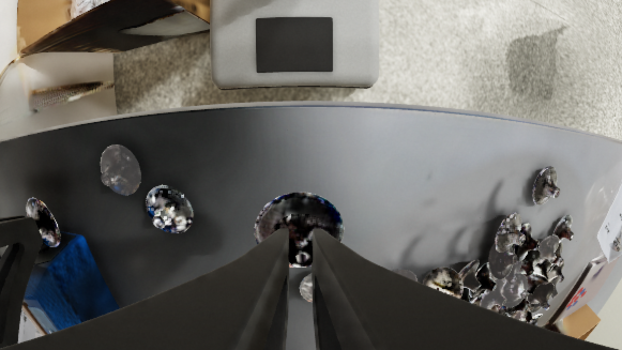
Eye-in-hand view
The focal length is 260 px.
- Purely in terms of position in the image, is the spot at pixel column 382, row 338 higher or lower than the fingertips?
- The spot at pixel column 382, row 338 is lower in the image.
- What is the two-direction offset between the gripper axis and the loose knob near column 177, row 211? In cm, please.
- Move 6.5cm left and 1.4cm down.
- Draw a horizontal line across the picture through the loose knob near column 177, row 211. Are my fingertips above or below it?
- The fingertips appear below the loose knob near column 177, row 211 in the picture.
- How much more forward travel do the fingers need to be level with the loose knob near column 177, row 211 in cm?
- 4.7cm ahead.
